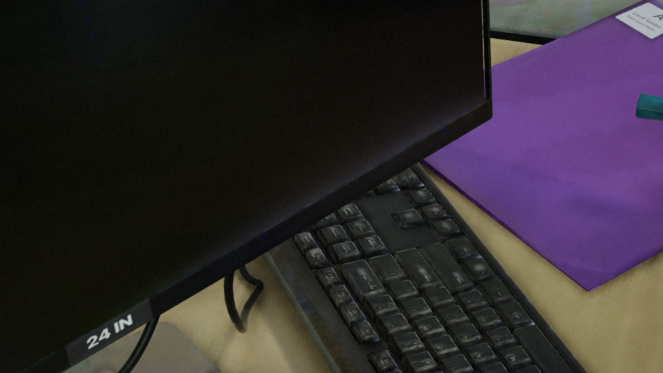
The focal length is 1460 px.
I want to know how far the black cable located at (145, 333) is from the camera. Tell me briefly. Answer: Roughly 749 mm from the viewpoint.
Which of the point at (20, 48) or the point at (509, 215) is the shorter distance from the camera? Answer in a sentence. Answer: The point at (20, 48) is closer.
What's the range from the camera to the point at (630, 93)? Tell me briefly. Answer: 1129 mm, roughly.
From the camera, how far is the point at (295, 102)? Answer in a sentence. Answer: That's 716 mm.
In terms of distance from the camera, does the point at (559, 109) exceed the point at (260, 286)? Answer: yes
